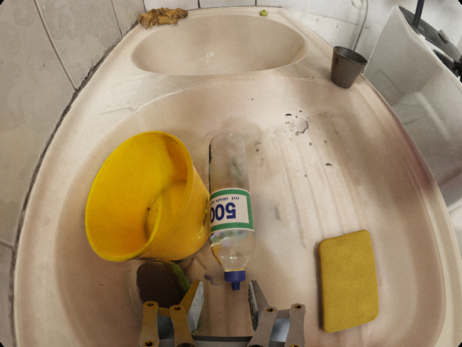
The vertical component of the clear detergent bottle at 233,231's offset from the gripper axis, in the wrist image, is 0.056 m up.
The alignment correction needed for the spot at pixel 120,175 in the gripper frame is 0.158 m left and 0.120 m up.
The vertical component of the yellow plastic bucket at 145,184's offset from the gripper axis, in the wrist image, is 0.110 m up.
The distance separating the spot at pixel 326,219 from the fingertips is 0.151 m.
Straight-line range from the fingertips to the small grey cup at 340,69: 0.348 m.
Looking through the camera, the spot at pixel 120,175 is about 0.258 m away.
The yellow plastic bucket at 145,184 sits 0.297 m from the camera.
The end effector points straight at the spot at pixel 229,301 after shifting 0.003 m right and 0.042 m down.
